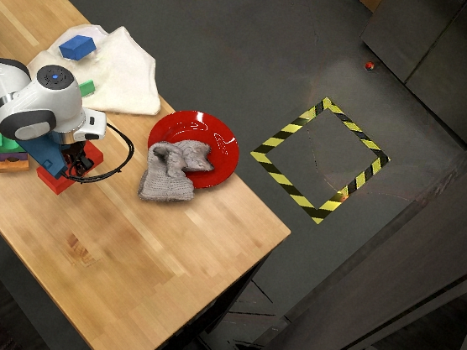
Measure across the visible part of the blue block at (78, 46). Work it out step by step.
Actual size ≈ 10.3 cm
Edges: (63, 56), (92, 39)
Size in pixels = √((92 - 63)² + (56 - 39)²) = 34 px
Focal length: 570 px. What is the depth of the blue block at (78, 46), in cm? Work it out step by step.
Distance = focal length × actual size / size in pixels = 570 × 10.3 / 34 = 172.7 cm
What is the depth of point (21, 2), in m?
1.766
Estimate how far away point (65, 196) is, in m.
1.482
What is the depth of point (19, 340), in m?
2.232
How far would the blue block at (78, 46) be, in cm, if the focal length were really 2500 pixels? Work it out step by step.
Distance = focal length × actual size / size in pixels = 2500 × 10.3 / 34 = 757.4 cm
